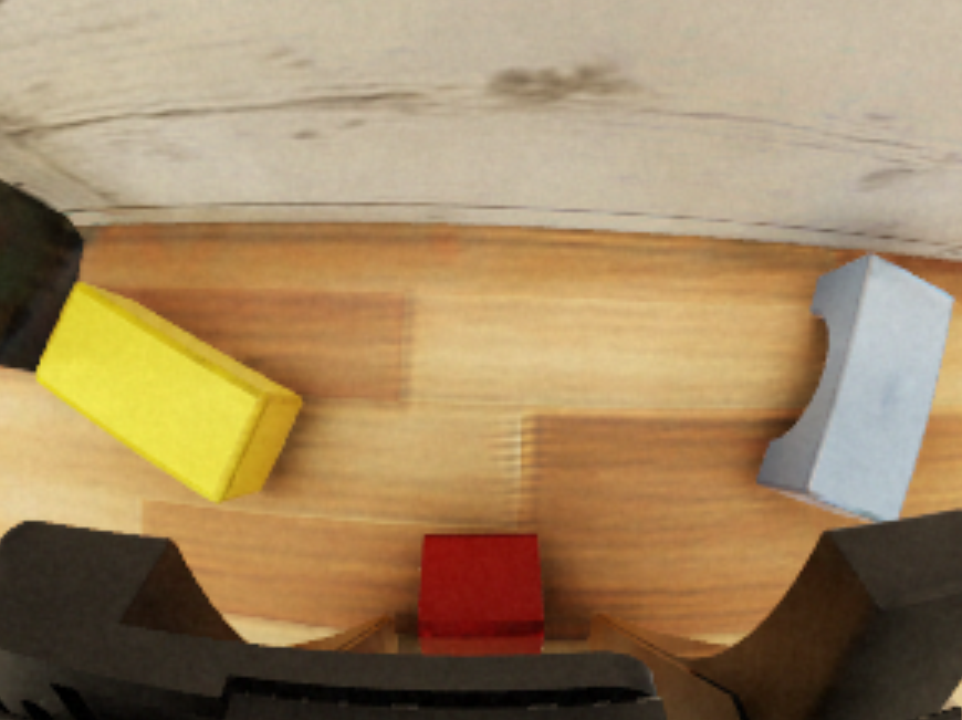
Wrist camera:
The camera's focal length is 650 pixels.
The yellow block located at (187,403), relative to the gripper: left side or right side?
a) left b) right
a
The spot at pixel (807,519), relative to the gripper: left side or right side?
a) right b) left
a
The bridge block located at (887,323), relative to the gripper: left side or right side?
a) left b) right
b
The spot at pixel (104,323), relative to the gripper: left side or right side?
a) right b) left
b
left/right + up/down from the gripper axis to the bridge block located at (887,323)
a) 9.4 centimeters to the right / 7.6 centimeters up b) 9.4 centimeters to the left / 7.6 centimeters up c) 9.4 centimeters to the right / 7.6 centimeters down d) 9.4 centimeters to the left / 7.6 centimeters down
a
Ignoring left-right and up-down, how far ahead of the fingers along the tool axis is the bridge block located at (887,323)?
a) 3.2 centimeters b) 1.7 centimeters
b
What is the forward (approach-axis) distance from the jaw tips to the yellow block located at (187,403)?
0.7 centimeters.
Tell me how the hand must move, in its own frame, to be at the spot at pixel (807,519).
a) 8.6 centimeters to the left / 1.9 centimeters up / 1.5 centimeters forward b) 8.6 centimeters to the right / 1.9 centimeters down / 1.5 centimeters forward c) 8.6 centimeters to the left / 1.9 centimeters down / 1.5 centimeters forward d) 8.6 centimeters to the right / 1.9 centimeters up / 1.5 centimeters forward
d
